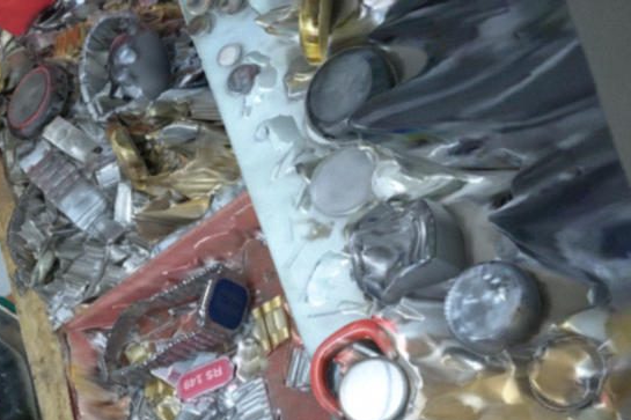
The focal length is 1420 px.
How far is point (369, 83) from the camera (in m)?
0.70
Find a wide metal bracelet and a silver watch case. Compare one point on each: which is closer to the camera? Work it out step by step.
Wide metal bracelet: at (68, 200), depth ≈ 92.7 cm
Silver watch case: at (374, 400), depth ≈ 66.7 cm
Depths: 66.7 < 92.7
Closer to the camera: silver watch case
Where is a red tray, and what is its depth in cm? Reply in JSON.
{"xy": [177, 252], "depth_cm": 85.2}
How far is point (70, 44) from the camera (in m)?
0.99
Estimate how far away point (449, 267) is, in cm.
66.4
